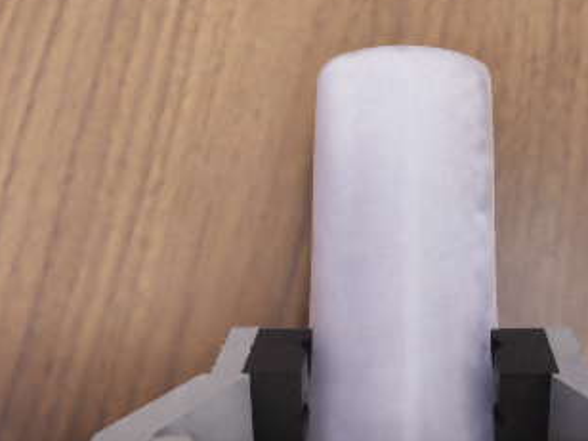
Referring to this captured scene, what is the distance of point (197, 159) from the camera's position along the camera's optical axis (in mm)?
183

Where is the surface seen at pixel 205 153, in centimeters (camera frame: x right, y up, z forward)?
(-1.9, 1.7, 18.3)

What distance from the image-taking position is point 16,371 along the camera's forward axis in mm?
179

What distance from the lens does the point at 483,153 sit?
5.22 inches

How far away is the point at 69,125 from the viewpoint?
0.621ft

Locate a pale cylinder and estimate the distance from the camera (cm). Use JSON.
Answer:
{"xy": [428, 201], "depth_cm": 12.6}

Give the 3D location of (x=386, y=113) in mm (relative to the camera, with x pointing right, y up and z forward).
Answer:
(18, 20, 130)

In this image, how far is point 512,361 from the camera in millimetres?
118

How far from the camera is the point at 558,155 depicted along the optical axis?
17.0 cm

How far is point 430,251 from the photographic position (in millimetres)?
125

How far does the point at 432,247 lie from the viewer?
125 millimetres
